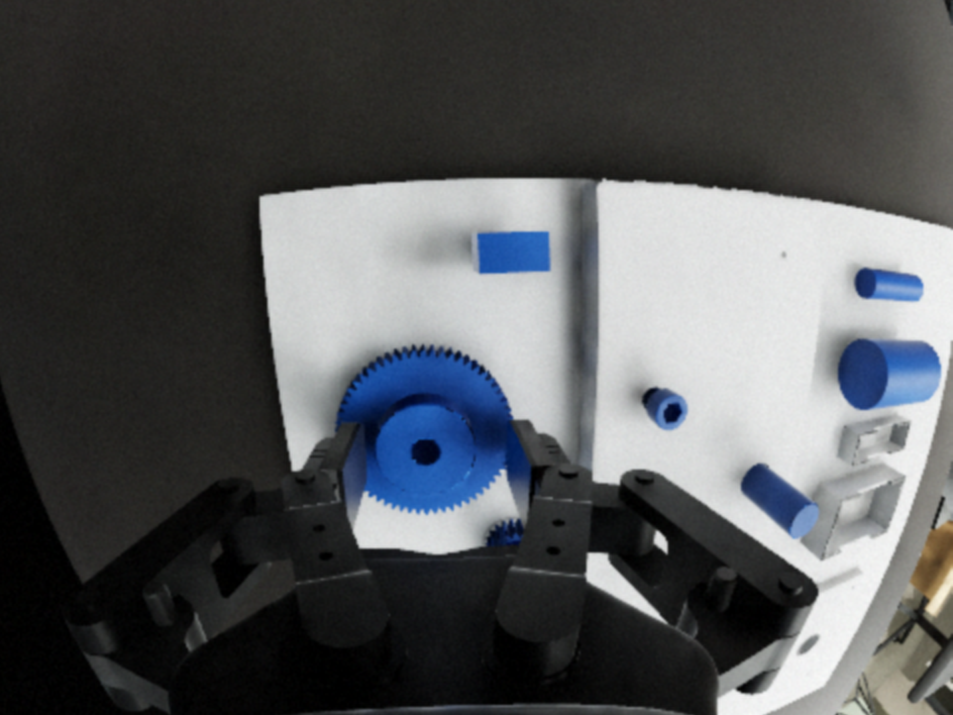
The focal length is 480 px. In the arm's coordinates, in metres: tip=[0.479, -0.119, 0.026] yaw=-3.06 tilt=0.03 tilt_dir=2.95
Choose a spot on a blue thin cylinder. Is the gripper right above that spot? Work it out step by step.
Blue thin cylinder: at (876, 290)
Going straight down, the gripper lands at: (434, 430)
Offset right in the image ≈ 0.201 m
Offset up in the image ≈ 0.058 m
Image right, in the arm's axes = (cos(yaw), sin(yaw)) = (cos(-3.06), sin(-3.06)) = (-0.997, -0.082)
Image up, in the arm's axes = (-sin(yaw), cos(yaw)) = (0.082, -0.997)
Move = offset right × image right + offset up × image up = 0.201 × (-0.997, -0.082) + 0.058 × (0.082, -0.997) = (-0.196, -0.074) m
New position = tip + move = (0.479, -0.119) + (-0.196, -0.074) = (0.283, -0.193) m
Distance to move = √((-0.196)² + (-0.074)²) = 0.210 m
Lined up (within 0.02 m)? 0.210 ≥ 0.02, so no
